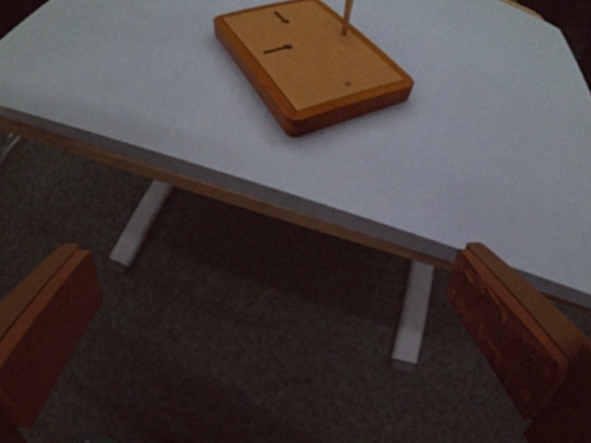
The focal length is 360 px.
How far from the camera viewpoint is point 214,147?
0.251m

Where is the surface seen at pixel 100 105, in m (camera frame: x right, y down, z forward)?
(-0.170, -0.101, 0.268)

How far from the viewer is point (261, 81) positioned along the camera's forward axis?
0.258m

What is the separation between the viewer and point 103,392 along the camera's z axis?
0.664 m

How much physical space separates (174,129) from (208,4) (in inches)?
8.35

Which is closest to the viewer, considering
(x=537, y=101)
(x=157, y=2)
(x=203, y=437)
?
(x=537, y=101)

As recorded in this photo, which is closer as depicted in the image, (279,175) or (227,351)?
(279,175)

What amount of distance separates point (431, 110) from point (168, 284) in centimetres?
71.2

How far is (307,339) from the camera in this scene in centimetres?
76.8

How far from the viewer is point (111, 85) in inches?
11.07

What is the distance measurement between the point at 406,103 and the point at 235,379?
654mm

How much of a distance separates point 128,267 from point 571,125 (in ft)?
2.894

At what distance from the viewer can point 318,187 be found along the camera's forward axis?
240 millimetres

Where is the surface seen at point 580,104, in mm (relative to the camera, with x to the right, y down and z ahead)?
(357, -140, 329)

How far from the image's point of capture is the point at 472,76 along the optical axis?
32.1cm

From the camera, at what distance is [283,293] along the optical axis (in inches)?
32.15

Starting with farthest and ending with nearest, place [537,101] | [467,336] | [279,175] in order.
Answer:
[467,336] > [537,101] > [279,175]

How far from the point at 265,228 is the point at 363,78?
655 millimetres

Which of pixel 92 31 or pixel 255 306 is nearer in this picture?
pixel 92 31

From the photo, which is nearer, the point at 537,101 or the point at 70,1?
the point at 537,101

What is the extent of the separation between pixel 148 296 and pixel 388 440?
2.108ft

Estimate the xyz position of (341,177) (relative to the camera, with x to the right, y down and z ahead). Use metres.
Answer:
(0.032, -0.030, 0.245)

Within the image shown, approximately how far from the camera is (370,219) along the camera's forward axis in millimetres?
231
